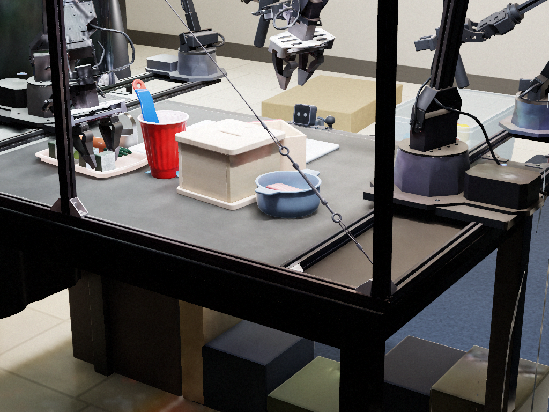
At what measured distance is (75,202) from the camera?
5.573ft

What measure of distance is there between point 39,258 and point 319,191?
1057 millimetres

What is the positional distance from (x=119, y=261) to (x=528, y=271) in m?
2.04

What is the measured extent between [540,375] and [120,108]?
1.09 metres

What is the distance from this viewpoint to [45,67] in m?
2.23

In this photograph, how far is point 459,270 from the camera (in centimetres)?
170.9

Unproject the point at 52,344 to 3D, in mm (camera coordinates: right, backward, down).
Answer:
(-645, -2911, 402)

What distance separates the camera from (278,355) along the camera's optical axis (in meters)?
2.48

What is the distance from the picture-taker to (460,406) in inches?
84.48

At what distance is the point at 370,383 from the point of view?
4.789 ft

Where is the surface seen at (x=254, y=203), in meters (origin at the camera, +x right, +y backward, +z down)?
(-0.036, -1.814, -0.005)

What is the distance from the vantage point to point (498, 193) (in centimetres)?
168.5

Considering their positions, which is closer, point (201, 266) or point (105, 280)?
point (201, 266)

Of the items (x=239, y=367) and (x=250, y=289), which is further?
(x=239, y=367)

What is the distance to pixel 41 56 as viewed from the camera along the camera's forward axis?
7.297 ft

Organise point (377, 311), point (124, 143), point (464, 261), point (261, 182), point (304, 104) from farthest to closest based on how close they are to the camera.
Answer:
point (304, 104) > point (124, 143) > point (261, 182) > point (464, 261) > point (377, 311)

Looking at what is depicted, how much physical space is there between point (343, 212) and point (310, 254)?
24.8 centimetres

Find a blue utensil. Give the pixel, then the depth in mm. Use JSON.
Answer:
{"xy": [143, 94], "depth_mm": 1931}
